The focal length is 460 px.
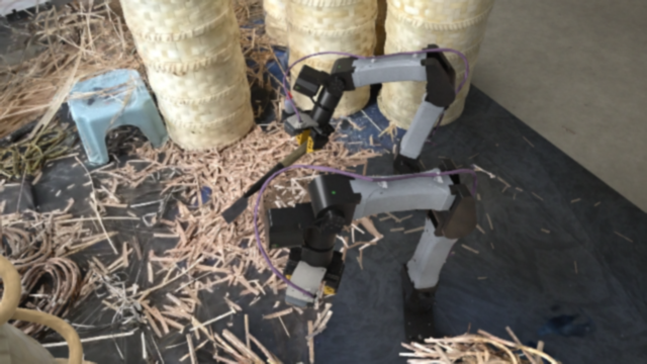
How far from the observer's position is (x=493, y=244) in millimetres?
1280

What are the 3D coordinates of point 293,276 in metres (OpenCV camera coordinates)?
(-0.053, 0.168, 0.818)

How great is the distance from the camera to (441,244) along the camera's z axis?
35.01 inches

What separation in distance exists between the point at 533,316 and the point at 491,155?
573 mm

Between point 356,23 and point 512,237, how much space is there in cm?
76.6

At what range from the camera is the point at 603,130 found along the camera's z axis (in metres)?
1.617

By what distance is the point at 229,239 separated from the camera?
49.58 inches

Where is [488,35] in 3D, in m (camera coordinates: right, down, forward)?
(0.732, -0.647, 2.033)

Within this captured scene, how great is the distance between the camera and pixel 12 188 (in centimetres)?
137.6

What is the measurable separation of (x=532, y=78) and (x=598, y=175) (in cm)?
52.8

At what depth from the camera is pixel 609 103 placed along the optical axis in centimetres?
172.4

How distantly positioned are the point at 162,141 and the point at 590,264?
131.9 centimetres

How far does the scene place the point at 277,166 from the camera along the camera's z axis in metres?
1.271

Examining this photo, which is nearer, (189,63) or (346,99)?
(189,63)

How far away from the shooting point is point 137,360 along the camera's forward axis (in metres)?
1.042

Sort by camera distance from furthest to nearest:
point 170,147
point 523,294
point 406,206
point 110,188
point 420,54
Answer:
point 170,147, point 110,188, point 523,294, point 420,54, point 406,206

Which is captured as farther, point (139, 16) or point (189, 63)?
point (189, 63)
